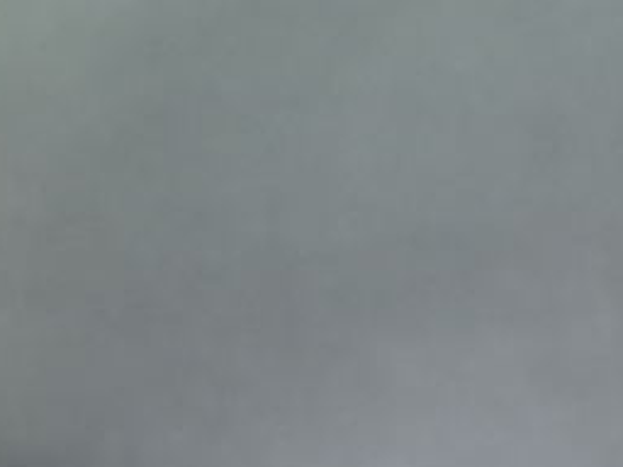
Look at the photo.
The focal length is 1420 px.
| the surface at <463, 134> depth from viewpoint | 159mm |
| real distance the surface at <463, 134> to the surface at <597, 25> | 19mm |
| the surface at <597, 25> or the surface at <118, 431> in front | The surface at <597, 25> |
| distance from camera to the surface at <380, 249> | 164mm |
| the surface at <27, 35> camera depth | 203mm |
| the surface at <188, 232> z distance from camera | 181mm |
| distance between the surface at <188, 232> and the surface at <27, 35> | 43mm |
